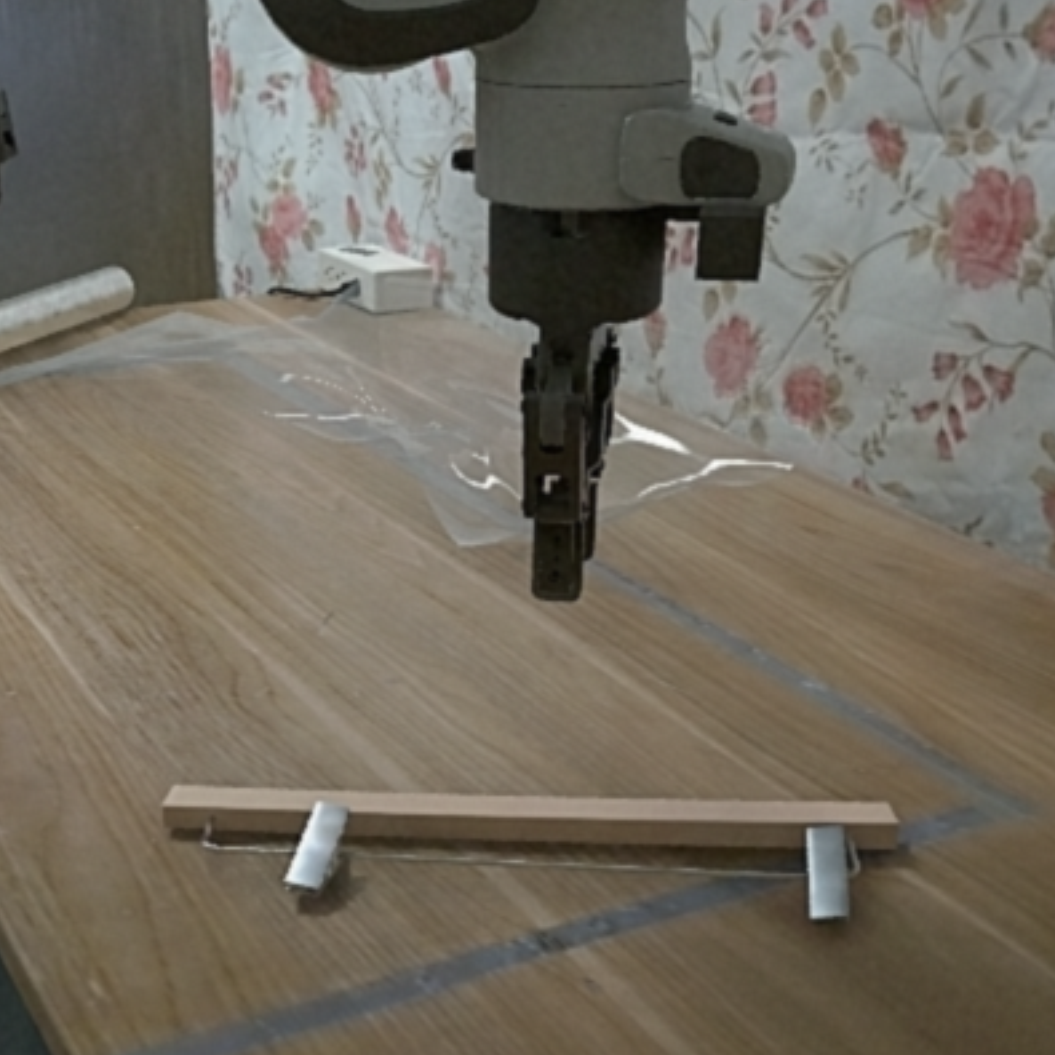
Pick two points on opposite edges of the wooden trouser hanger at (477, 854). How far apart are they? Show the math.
Actual span ≈ 29.9 cm
Opposite edges: (205, 848), (859, 864)
Apparent span = √((859 - 205)² + (864 - 848)²) = 654 px
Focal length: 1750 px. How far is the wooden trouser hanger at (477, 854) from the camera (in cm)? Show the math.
Distance from the camera = focal length × actual span / apparent span = 1750 × 29.9 / 654 = 80.0 cm
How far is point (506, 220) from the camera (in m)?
0.721
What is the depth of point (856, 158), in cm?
130.5
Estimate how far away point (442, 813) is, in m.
0.845
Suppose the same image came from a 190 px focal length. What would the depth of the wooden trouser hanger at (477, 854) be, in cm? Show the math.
Distance from the camera = focal length × actual span / apparent span = 190 × 29.9 / 654 = 8.7 cm
